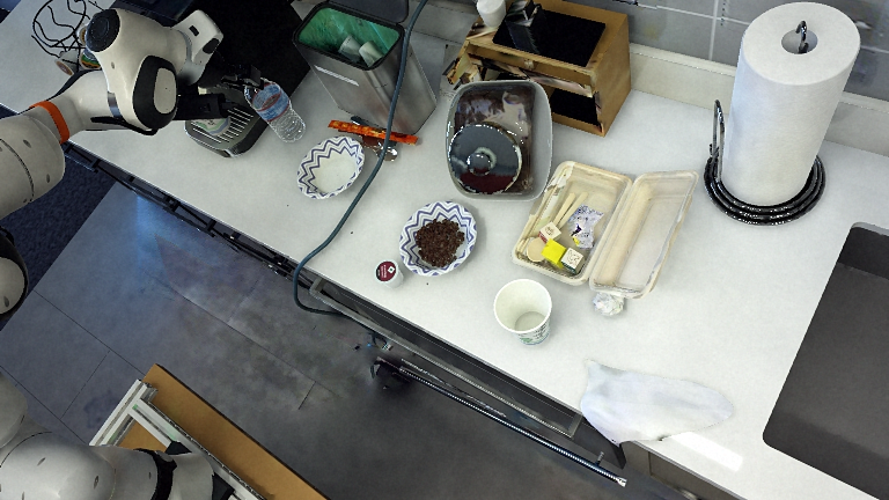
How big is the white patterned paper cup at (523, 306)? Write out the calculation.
True size ~ 10.4 cm
Opposite edges: (502, 288), (549, 329)
Size in the image = sqrt((549 - 502)**2 + (329 - 288)**2) = 62 px
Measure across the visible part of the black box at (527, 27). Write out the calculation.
True size ~ 6.1 cm
Opposite edges: (509, 33), (546, 21)
Size in the image = sqrt((546 - 509)**2 + (33 - 21)**2) = 39 px
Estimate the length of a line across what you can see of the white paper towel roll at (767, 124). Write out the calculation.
True size ~ 32.1 cm
Opposite edges: (738, 199), (816, 3)
Size in the image = sqrt((816 - 738)**2 + (199 - 3)**2) = 211 px
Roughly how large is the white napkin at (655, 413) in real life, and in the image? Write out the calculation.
True size ~ 18.7 cm
Opposite edges: (582, 398), (710, 425)
Size in the image = sqrt((710 - 582)**2 + (425 - 398)**2) = 131 px
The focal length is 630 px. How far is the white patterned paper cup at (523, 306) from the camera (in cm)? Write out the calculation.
Depth = focal length * true size / size in the image = 630 * 10.4 / 62 = 105.7 cm
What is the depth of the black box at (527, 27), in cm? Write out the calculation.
Depth = focal length * true size / size in the image = 630 * 6.1 / 39 = 98.5 cm
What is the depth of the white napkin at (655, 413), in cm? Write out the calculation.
Depth = focal length * true size / size in the image = 630 * 18.7 / 131 = 89.9 cm
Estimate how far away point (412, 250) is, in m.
1.177
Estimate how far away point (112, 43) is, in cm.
93.0
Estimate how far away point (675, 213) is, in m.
0.995
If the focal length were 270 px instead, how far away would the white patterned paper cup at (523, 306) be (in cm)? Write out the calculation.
Depth = focal length * true size / size in the image = 270 * 10.4 / 62 = 45.3 cm
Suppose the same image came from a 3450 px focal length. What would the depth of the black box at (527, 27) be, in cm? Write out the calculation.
Depth = focal length * true size / size in the image = 3450 * 6.1 / 39 = 539.6 cm
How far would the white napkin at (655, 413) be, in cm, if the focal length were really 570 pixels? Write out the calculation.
Depth = focal length * true size / size in the image = 570 * 18.7 / 131 = 81.4 cm
